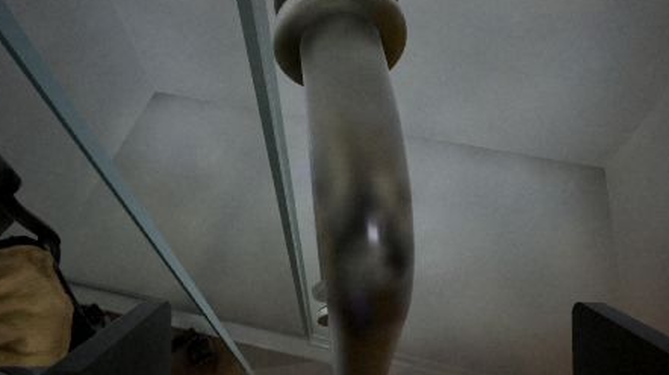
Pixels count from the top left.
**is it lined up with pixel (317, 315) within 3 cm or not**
No.

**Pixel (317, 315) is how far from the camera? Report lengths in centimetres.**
Around 27.0 cm.

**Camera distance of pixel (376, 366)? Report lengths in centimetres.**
Around 12.1 cm.

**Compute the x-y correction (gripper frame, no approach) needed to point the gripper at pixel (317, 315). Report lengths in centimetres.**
2.1 cm to the left, 4.7 cm down.

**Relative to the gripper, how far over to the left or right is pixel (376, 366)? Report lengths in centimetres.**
0.2 cm to the right.

